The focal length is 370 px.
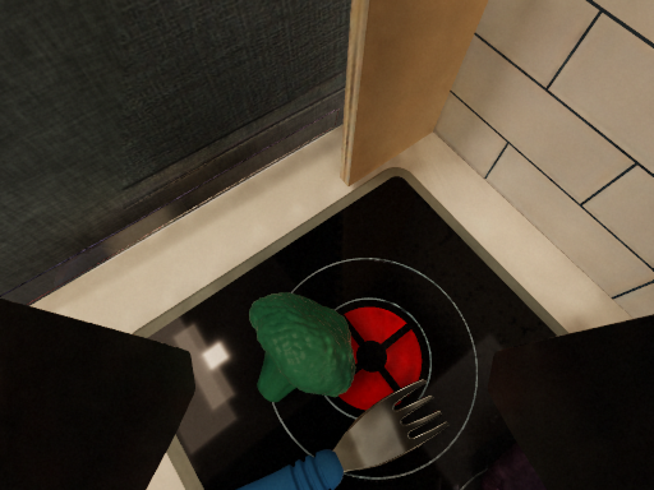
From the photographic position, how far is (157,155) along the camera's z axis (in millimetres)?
286

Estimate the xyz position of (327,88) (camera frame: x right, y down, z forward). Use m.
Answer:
(0.001, -0.146, 0.351)

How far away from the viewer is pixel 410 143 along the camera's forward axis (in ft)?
0.809

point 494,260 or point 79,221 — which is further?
point 79,221

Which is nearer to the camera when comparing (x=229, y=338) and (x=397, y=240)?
(x=229, y=338)

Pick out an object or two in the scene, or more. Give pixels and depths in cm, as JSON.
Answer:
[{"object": "green broccoli", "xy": [305, 333], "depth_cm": 15.2}, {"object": "blue handled utensil", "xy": [383, 435], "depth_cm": 17.5}]

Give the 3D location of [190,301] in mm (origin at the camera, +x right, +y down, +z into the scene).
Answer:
(-73, 31, 201)

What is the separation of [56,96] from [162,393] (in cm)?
21.2

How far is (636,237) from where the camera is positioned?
0.178 m

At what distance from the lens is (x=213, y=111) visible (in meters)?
0.287

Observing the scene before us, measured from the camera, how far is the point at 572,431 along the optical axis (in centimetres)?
6.2

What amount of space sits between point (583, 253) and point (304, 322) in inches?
6.43

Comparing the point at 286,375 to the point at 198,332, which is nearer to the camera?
the point at 286,375

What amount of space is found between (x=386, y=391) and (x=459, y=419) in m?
0.037

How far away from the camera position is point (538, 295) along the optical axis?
0.690 feet

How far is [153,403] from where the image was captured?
0.071 meters

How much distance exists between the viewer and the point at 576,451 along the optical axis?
0.200 feet

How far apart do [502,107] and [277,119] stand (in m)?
0.201
